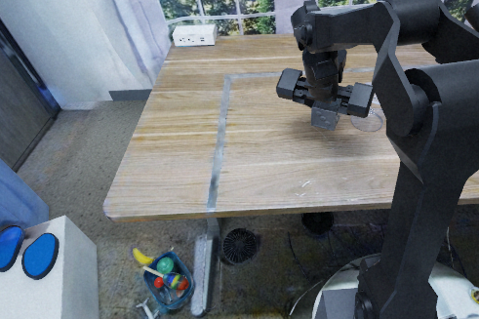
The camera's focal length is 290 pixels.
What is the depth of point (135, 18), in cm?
99.8
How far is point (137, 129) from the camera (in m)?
0.73
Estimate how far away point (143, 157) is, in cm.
66.4
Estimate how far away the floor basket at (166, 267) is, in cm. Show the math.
Physical size ≈ 22.3 cm
Opposite edges: (155, 259), (184, 304)
Size in pixels = √((184 − 155)² + (304 − 259)²) = 54 px
Distance = focal length × physical size ÷ size in pixels = 290 × 22.3 ÷ 54 = 119.8 cm
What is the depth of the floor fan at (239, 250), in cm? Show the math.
Physical size ≈ 15.9 cm
Opposite edges: (239, 228), (239, 264)
Size in pixels = 264 − 228 = 36 px
Distance = focal length × physical size ÷ size in pixels = 290 × 15.9 ÷ 36 = 128.1 cm
